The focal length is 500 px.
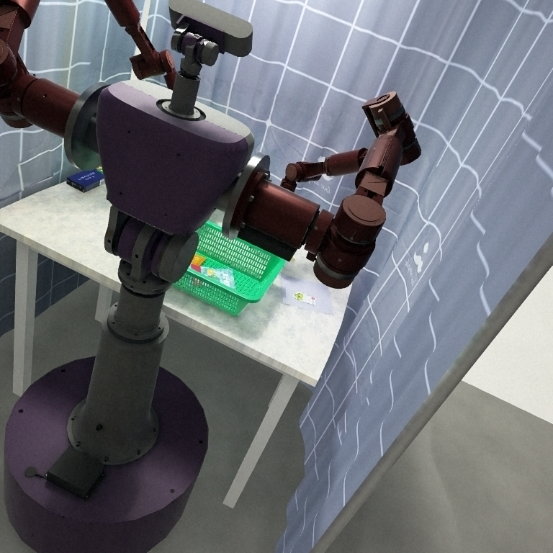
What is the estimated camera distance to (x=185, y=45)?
2.726 ft

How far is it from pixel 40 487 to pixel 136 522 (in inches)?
10.05

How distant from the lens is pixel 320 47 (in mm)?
1454

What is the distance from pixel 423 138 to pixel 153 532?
134.2 cm

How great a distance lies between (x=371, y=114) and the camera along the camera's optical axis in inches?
45.45

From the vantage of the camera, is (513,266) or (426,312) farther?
(426,312)

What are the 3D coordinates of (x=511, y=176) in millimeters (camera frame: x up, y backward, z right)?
(180, -889, 421)

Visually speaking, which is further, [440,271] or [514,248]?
[440,271]

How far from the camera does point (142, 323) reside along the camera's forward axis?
3.762ft

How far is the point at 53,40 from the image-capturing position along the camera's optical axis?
131.2cm

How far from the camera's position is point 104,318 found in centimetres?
119.1

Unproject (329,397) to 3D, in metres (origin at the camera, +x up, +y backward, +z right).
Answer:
(-0.410, -1.691, 0.180)

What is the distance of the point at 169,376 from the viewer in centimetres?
165.1

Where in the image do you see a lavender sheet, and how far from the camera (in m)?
(306, 285), 1.549 m

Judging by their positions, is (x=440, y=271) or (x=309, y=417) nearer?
(x=440, y=271)

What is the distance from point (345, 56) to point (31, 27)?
2.743ft

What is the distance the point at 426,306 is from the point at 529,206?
36.5 centimetres

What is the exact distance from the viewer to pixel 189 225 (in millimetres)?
945

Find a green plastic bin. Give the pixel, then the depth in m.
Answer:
[224, 302], 1.304 m
